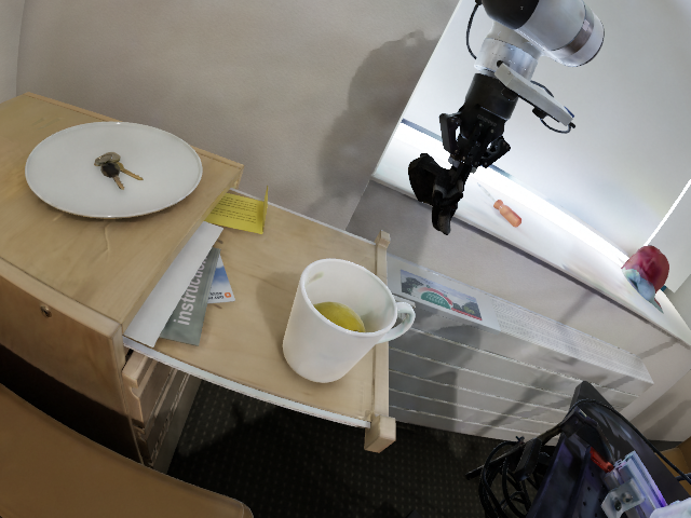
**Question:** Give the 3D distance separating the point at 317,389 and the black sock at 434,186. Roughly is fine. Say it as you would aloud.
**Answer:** thirty-four centimetres

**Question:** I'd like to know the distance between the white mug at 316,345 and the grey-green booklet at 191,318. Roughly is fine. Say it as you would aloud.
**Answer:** fourteen centimetres

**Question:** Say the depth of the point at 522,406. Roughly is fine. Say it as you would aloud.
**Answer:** ninety centimetres

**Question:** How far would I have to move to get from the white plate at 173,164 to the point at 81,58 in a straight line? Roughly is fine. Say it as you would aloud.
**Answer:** forty-four centimetres

